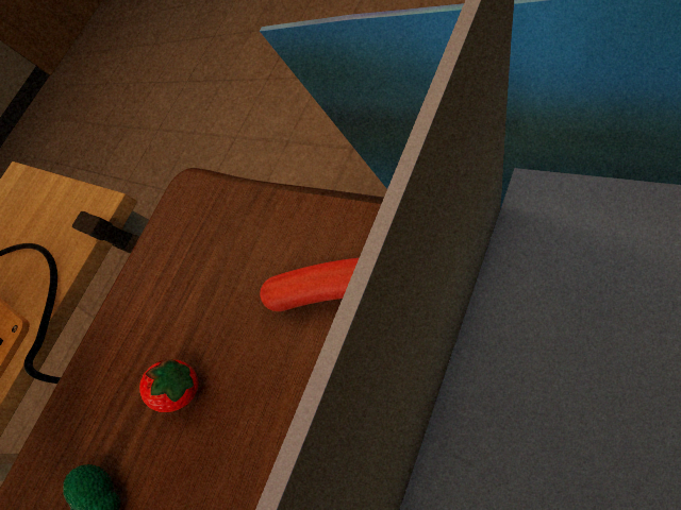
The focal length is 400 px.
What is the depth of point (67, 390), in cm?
38.3
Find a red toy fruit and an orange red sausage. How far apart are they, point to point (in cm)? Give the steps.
Red toy fruit: at (170, 375), depth ≈ 28.5 cm
Orange red sausage: at (305, 286), depth ≈ 26.8 cm
Offset across the image ≈ 11.8 cm
Depth offset = 28.5 − 26.8 = 1.7 cm
Total distance = √(offset across the image² + depth offset²) = √(11.8² + 1.7²) = 11.9 cm
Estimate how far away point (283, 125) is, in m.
1.54
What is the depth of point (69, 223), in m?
0.52
